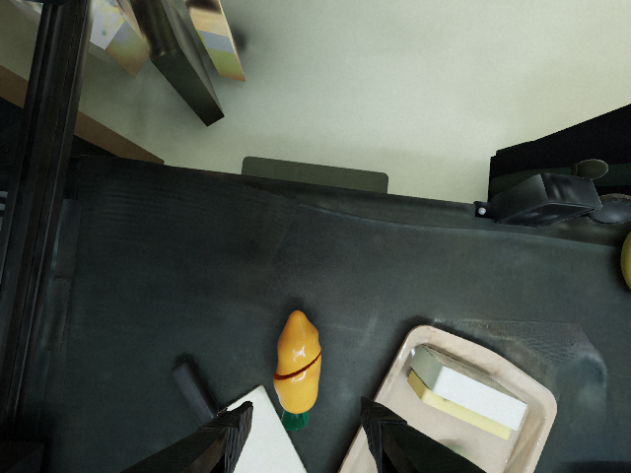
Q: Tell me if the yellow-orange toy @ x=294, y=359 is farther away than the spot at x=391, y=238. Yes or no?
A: No.
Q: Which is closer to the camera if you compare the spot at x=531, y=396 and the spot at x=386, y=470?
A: spot at x=386, y=470
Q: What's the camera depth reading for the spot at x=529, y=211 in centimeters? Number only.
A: 16.7
